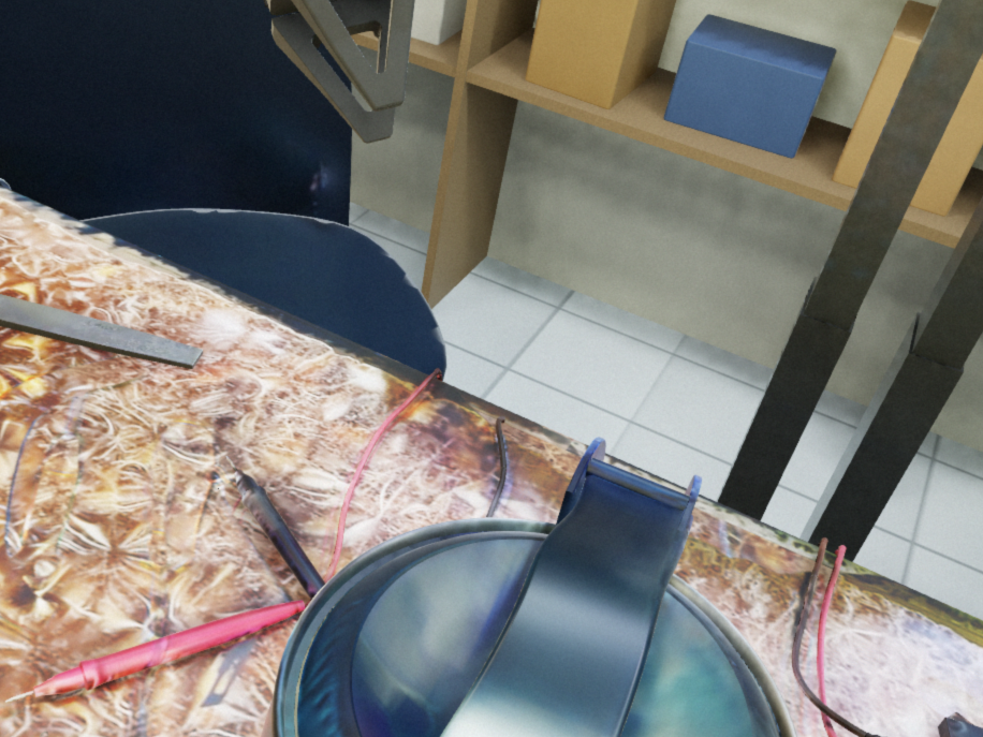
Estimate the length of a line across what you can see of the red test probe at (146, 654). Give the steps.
Actual span ≈ 14.0 cm
Endpoints: (8, 701), (303, 603)
Span in the image = √((303 − 8)² + (701 − 603)²) = 311 px
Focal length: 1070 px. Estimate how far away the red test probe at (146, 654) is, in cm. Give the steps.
Distance = focal length × actual span / span in the image = 1070 × 14.0 / 311 = 48.2 cm
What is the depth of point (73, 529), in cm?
55.4
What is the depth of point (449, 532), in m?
0.288
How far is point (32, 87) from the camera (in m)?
1.496
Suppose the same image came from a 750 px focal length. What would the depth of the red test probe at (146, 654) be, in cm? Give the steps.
Distance = focal length × actual span / span in the image = 750 × 14.0 / 311 = 33.8 cm
